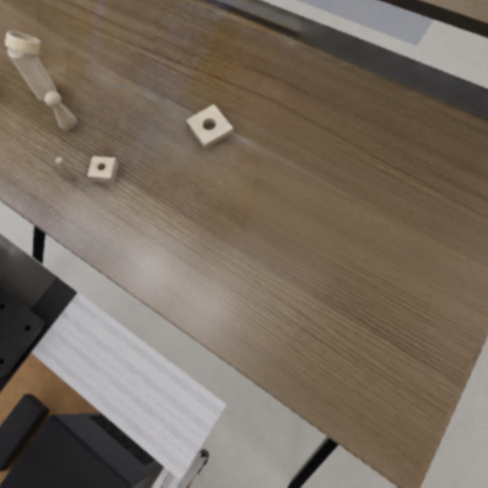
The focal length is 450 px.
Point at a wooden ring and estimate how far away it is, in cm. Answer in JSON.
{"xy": [10, 42], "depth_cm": 53.4}
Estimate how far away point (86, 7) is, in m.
0.694
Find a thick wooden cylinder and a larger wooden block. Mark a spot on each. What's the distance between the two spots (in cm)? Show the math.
Thick wooden cylinder: pixel (37, 82), depth ≈ 58.8 cm
Larger wooden block: pixel (214, 117), depth ≈ 57.1 cm
Difference across the image ≈ 23.4 cm
Depth difference = 58.8 - 57.1 = 1.7 cm
Total distance = √(difference across the image² + depth difference²) = √(23.4² + 1.7²) = 23.5 cm
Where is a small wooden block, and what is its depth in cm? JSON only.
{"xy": [108, 170], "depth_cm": 54.9}
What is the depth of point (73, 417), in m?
0.743
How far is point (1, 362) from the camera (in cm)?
46.7
